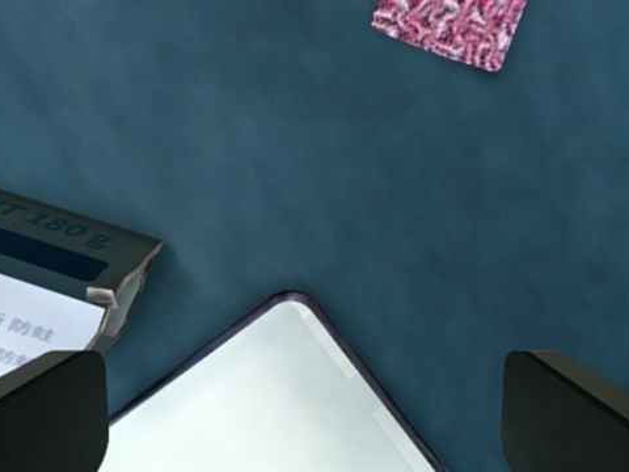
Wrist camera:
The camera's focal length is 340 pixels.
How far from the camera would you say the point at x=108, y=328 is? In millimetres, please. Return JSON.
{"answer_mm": 148}
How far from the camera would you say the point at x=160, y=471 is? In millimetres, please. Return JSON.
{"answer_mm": 150}
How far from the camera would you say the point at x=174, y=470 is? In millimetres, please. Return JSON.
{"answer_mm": 150}
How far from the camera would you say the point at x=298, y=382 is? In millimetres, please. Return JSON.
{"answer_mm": 146}
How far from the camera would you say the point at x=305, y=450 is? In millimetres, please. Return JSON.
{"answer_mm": 149}
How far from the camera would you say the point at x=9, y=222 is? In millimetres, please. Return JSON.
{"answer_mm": 126}
